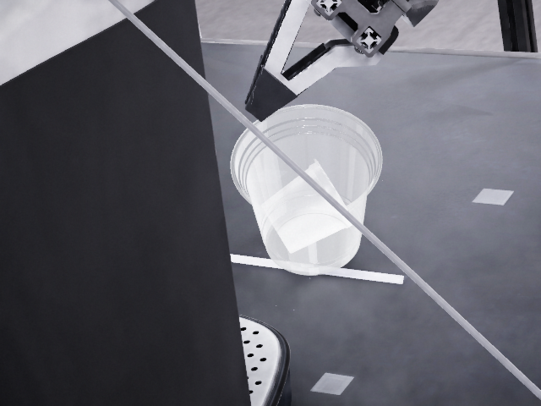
> Is the separation between the point at (517, 237) and the camera under 230 cm?
yes
> Please report the distance between the lens and the point at (111, 366). A rough figure will do. Use a full sentence.
The distance between the lens and the point at (111, 366) is 65 cm.
> Quick one: the point at (481, 168) or the point at (118, 258), which is farther out from the camera? Use a full sentence.
Seen from the camera, of the point at (118, 258) and the point at (481, 168) the further one is the point at (481, 168).
> Does the point at (199, 257) appear deeper in the image than the point at (2, 310)?
yes
